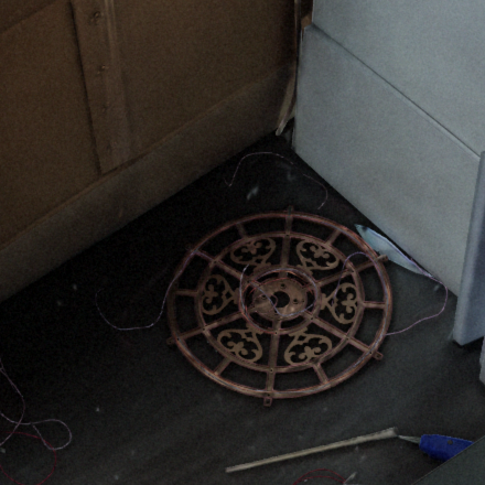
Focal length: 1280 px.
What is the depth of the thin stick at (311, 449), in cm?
138.7
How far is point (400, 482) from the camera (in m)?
1.368
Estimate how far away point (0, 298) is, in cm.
147.9
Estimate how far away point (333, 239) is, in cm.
156.0
